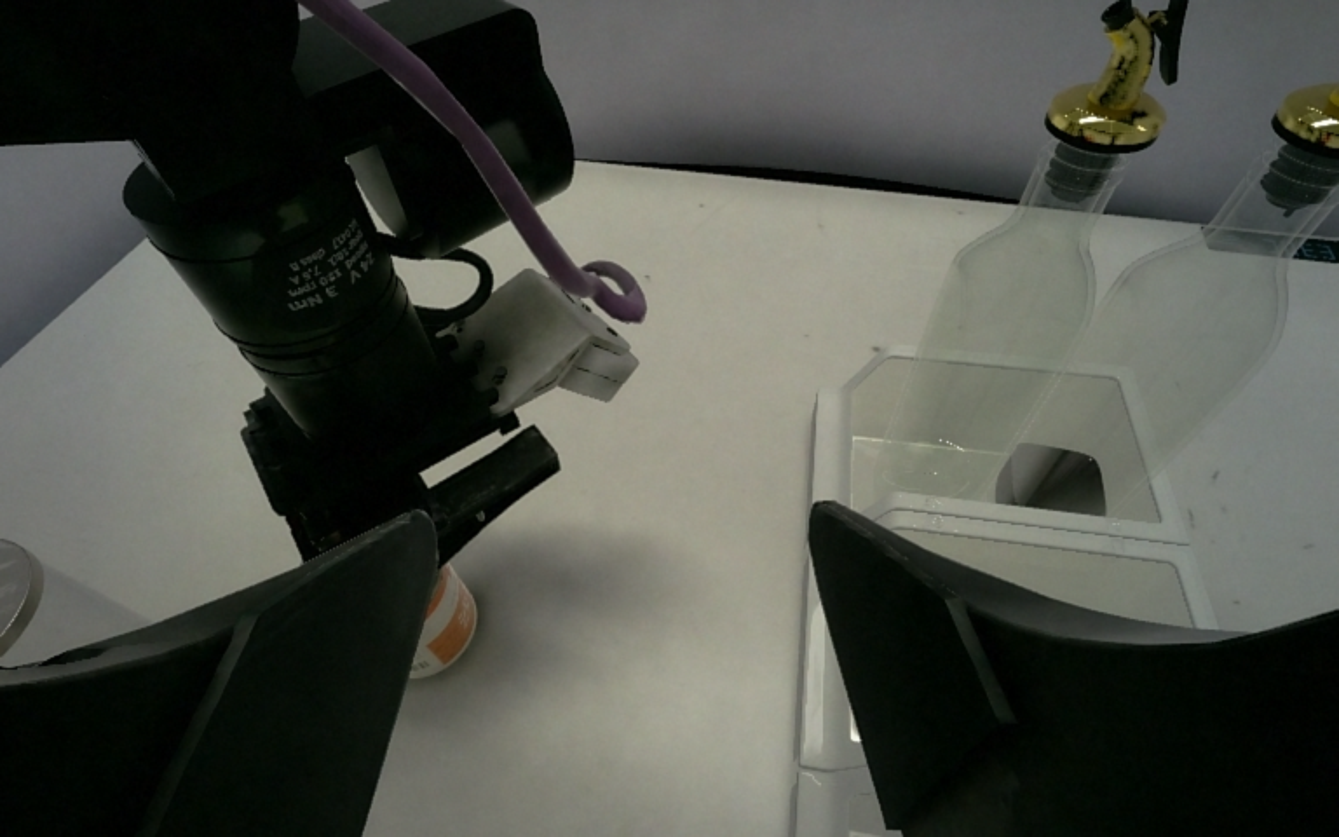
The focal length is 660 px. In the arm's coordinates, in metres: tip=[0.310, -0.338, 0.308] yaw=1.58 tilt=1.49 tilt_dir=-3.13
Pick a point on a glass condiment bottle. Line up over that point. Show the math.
Glass condiment bottle: at (1031, 265)
Going straight down, the gripper lands at: (672, 751)
Error right in the picture ≈ 0.157 m
Error up in the picture ≈ 0.130 m
Picture right, in the arm's axes = (cos(yaw), sin(yaw)) = (cos(1.58), sin(1.58)) = (-0.009, 1.000)
Picture up, in the arm's axes = (-sin(yaw), cos(yaw)) = (-1.000, -0.009)
Move = error right · picture right + error up · picture up = 0.157 · (-0.009, 1.000) + 0.130 · (-1.000, -0.009) = (-0.131, 0.156) m
New position = tip + move = (0.310, -0.338) + (-0.131, 0.156) = (0.179, -0.182) m
Length of the move = √((-0.131)² + 0.156²) = 0.204 m
Lined up before moving (within 0.02 m)? 0.204 ≥ 0.02, so no
